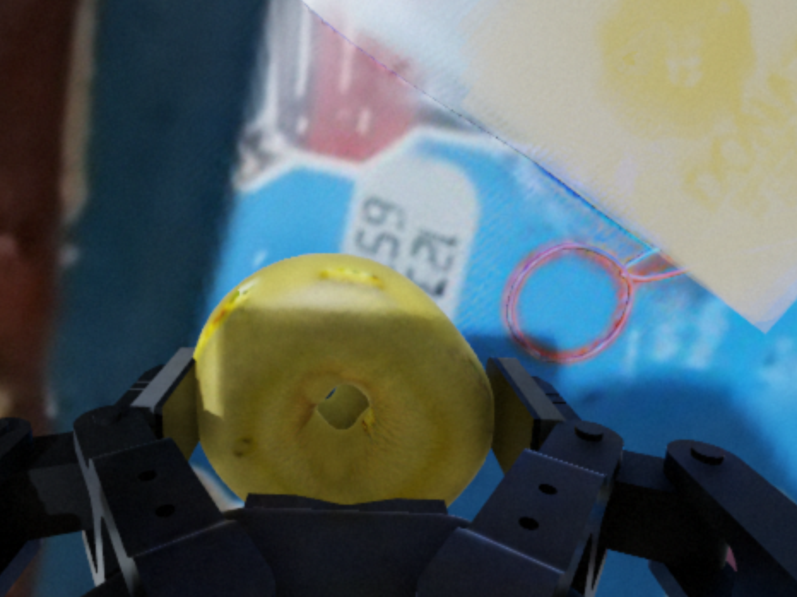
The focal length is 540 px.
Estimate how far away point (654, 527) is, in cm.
9.5
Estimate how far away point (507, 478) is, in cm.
7.9
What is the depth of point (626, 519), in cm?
9.7
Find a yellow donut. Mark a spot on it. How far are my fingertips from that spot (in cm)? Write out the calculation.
Where the fingertips would meet: pixel (347, 382), depth ≈ 15.0 cm
Yellow donut: pixel (416, 423), depth ≈ 13.2 cm
Forward = object depth − fingertip depth = 13.2 − 15.0 = -1.8 cm
Right of the fingertips ≈ 1.7 cm
Down from the fingertips ≈ 0.6 cm
Total distance = √(forward² + right² + down²) = √((-1.8)² + 1.7² + 0.6²) = 2.5 cm
